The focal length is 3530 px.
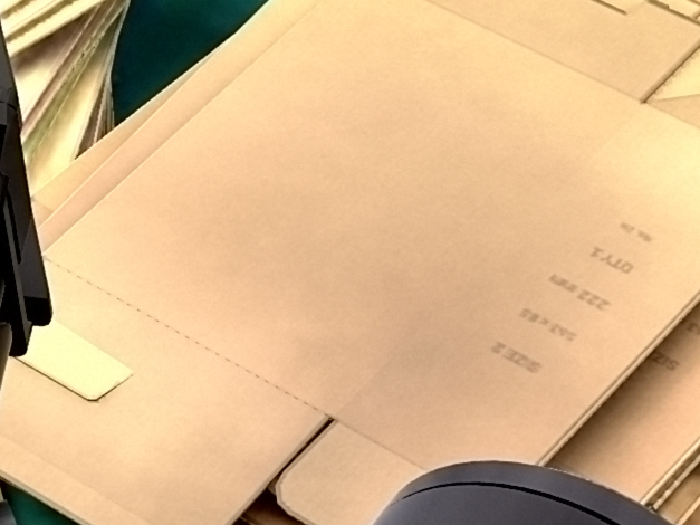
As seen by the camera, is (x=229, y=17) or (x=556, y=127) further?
(x=229, y=17)

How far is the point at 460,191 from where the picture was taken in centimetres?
153.0

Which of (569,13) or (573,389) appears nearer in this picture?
(573,389)

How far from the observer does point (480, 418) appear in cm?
144.1

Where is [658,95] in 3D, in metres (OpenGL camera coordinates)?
(0.136, 0.074, -1.563)

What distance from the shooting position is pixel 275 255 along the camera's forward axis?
1.514 meters

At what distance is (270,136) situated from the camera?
1564 mm

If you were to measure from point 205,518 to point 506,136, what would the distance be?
0.240 meters

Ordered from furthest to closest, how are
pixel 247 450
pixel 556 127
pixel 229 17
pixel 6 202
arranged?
pixel 229 17, pixel 556 127, pixel 247 450, pixel 6 202

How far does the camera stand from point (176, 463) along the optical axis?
1444 millimetres

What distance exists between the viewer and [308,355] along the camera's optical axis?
1.472 meters

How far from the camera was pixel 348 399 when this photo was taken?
1.454 meters

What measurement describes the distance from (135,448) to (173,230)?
0.120 meters

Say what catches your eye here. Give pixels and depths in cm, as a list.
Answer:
- flattened brown cardboard box (443,295): 148.9 cm

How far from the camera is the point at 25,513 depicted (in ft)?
5.028

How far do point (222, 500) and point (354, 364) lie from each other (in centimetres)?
8.5

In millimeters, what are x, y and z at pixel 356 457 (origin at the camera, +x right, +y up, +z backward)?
(3, -79, -1432)

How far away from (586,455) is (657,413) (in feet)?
0.118
